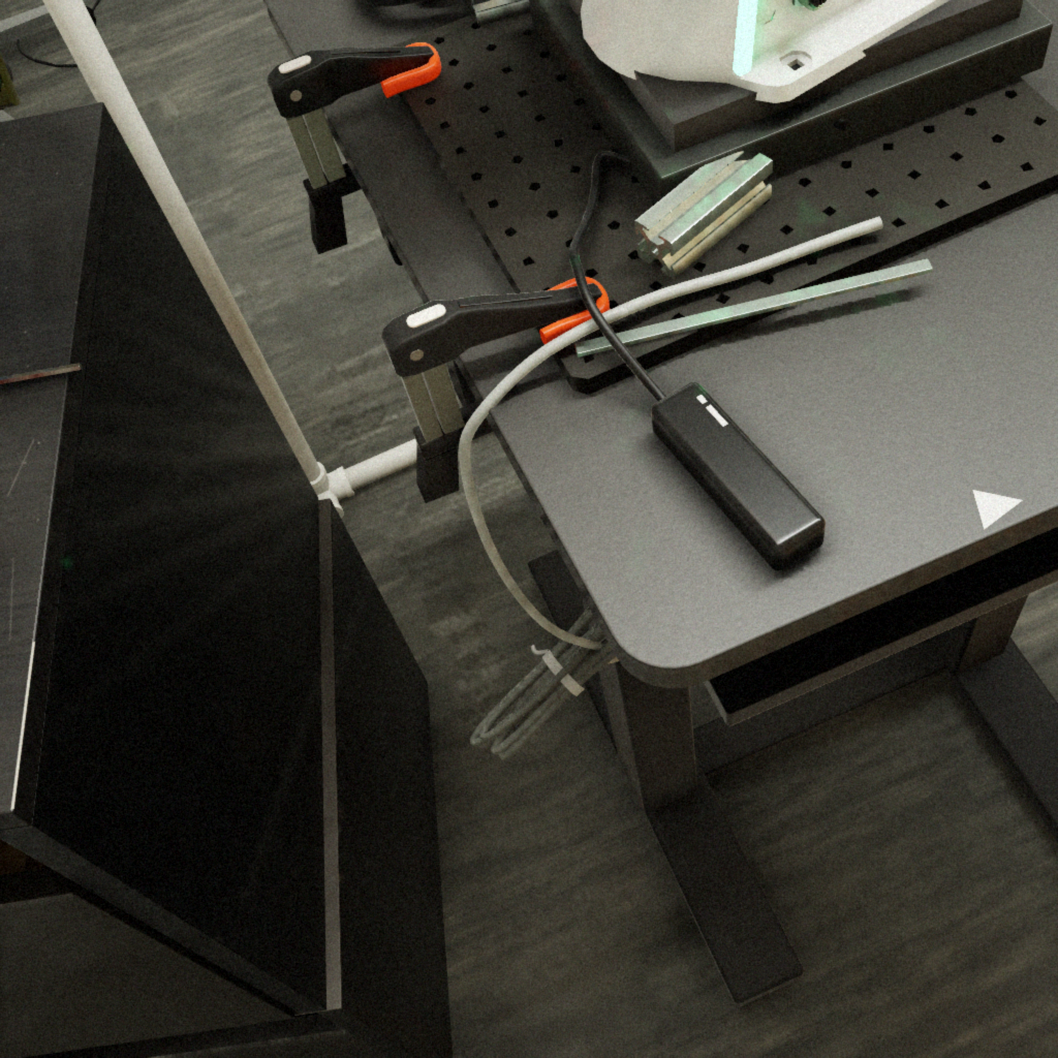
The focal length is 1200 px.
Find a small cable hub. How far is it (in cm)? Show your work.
Pixel: (678, 415)
Opposite edges: (669, 394), (807, 554)
Span in the image = sqrt((807 - 669)^2 + (554 - 394)^2) = 211 px
Actual span: about 10.2 cm
Depth = focal length * actual span / span in the image = 1200 * 10.2 / 211 = 58.0 cm
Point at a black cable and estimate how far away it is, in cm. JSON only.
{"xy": [603, 328], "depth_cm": 59.2}
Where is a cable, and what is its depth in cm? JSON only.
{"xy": [495, 559], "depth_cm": 74.4}
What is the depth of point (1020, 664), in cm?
146.7
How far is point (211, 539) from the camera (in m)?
0.873
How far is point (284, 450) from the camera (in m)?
1.120
